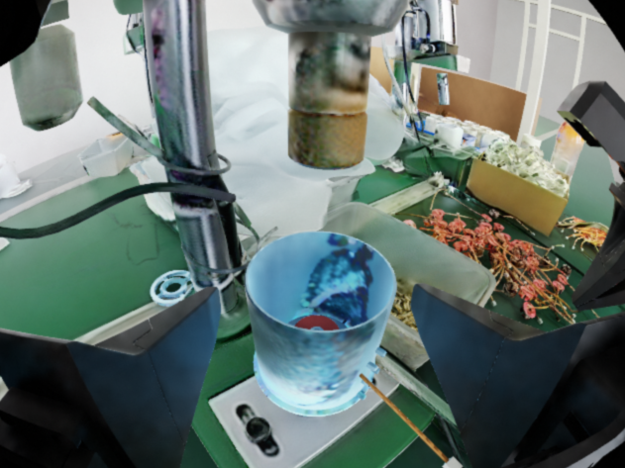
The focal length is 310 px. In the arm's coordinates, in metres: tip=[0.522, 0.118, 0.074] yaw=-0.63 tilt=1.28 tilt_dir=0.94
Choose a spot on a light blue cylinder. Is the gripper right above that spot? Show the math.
Light blue cylinder: pixel (320, 266)
Where the gripper would land: (316, 327)
Error right in the image ≈ 0.002 m
Error up in the image ≈ 0.021 m
Image right, in the arm's axes = (cos(yaw), sin(yaw)) = (cos(-0.63), sin(-0.63)) = (0.808, -0.589)
Image up, in the arm's axes = (-sin(yaw), cos(yaw)) = (0.589, 0.808)
Move = error right * image right + error up * image up = 0.002 * (0.808, -0.589) + 0.021 * (0.589, 0.808) = (0.014, 0.016) m
Target = tip + move = (0.522, 0.118) + (0.014, 0.016) = (0.536, 0.134) m
Length of the move = sqrt(0.014^2 + 0.016^2) = 0.021 m
Lined up (within 0.02 m)? 0.021 >= 0.02, so no
